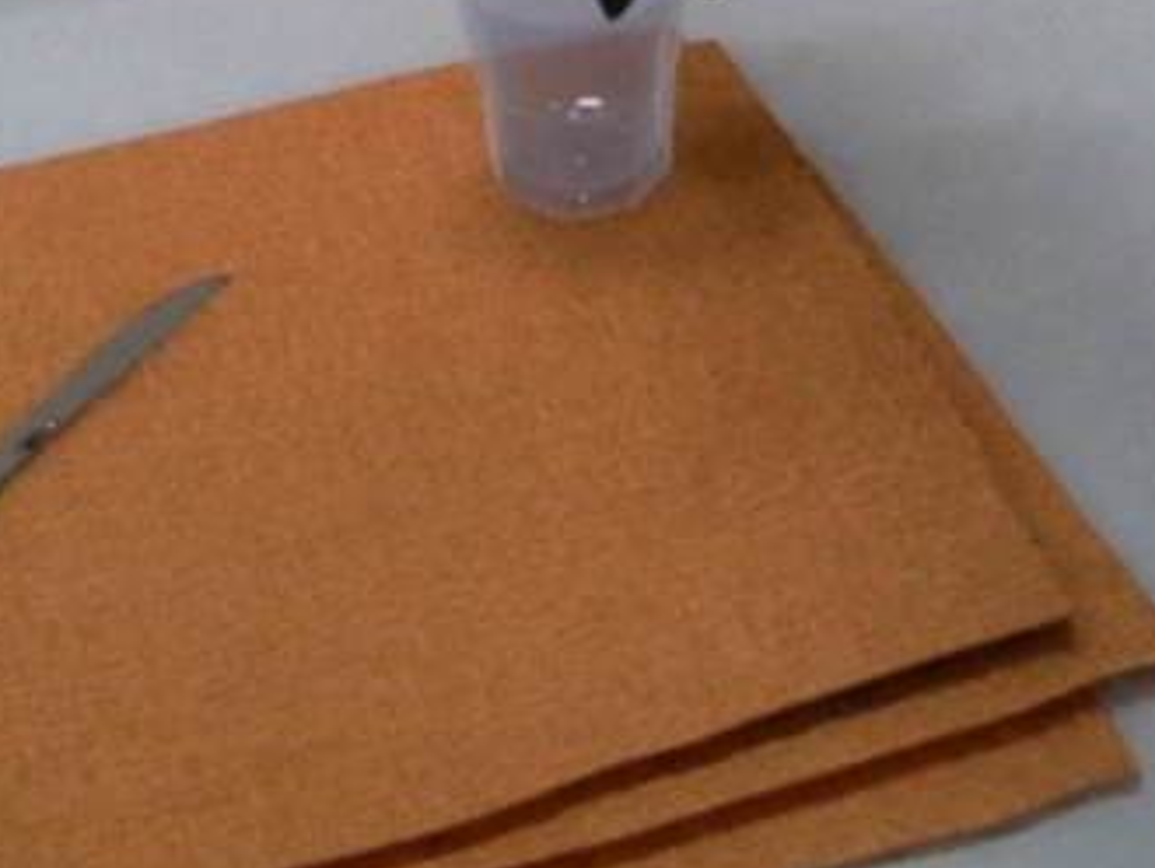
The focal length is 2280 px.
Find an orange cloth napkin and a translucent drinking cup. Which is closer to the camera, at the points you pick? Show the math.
Orange cloth napkin: at (456, 603), depth ~ 66.3 cm
Translucent drinking cup: at (554, 120), depth ~ 78.5 cm
Compare the depths: 66.3 < 78.5
Answer: orange cloth napkin
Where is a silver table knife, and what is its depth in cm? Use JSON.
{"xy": [113, 362], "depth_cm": 75.9}
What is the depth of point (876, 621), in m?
0.635
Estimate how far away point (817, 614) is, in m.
0.640
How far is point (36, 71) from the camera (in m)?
0.923
